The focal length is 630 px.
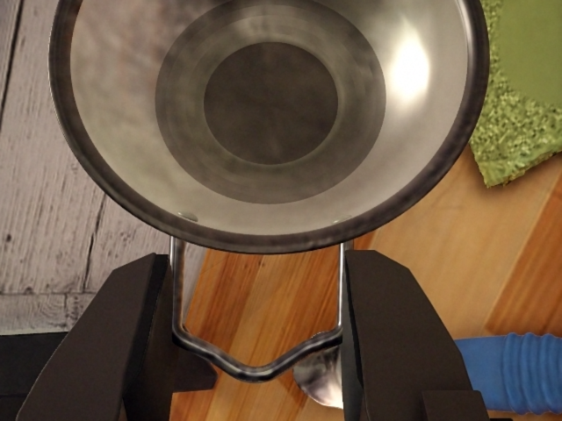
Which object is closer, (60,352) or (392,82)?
(60,352)

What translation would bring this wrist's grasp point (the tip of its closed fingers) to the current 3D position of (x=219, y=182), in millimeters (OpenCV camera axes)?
(-12, -24, 30)

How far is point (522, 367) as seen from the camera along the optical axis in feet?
0.602

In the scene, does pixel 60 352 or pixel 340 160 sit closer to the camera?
pixel 60 352

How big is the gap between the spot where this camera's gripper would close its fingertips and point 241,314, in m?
0.204

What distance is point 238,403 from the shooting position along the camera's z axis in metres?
0.324

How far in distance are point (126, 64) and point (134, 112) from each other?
13 millimetres

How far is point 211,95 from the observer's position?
16.7 cm

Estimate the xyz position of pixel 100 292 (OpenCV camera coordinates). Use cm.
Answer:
(-3.1, 1.4, 10.8)

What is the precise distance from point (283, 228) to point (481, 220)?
10.0 centimetres

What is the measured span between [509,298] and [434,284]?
1.21 inches

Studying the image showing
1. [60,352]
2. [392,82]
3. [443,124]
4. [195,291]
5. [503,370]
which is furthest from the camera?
[195,291]

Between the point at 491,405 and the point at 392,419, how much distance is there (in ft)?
0.394

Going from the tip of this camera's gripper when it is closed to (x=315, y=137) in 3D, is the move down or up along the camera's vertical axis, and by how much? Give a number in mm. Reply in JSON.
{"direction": "up", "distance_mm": 36}

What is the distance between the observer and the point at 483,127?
20.8cm

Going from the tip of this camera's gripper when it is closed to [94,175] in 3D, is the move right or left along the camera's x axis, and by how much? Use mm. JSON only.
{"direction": "left", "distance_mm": 34}

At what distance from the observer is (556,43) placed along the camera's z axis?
0.619 feet

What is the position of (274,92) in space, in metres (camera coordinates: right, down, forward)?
(-0.002, -0.031, 0.168)

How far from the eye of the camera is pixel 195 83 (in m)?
0.168

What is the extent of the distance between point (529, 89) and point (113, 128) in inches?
4.97

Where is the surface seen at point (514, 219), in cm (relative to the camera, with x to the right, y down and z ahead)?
(7.6, 0.3, 20.6)

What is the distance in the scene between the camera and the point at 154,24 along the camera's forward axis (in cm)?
16.4

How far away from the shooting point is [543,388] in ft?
0.588

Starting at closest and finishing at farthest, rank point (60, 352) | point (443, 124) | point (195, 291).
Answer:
point (60, 352), point (443, 124), point (195, 291)

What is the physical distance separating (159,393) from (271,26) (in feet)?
0.349

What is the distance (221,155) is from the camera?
0.162 metres

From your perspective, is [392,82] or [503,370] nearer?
[392,82]
